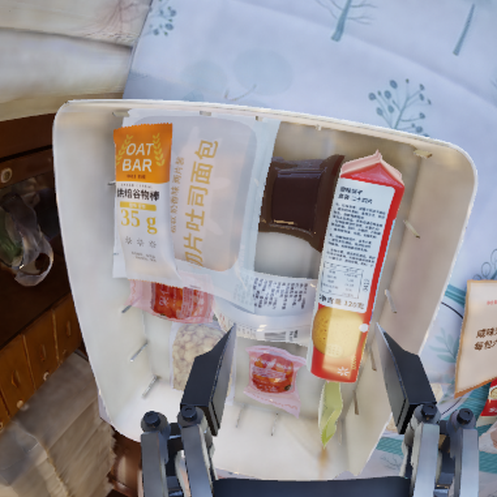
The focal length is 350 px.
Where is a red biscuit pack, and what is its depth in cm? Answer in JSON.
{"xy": [346, 288], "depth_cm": 21.5}
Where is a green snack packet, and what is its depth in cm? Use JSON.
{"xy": [328, 398], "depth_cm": 29.3}
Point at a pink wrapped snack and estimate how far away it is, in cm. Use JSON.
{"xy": [274, 389], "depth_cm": 30.9}
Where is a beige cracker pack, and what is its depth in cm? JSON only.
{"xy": [496, 348], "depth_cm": 27.4}
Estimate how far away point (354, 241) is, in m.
0.202
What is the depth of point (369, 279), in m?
0.210
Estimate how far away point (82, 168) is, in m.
0.209
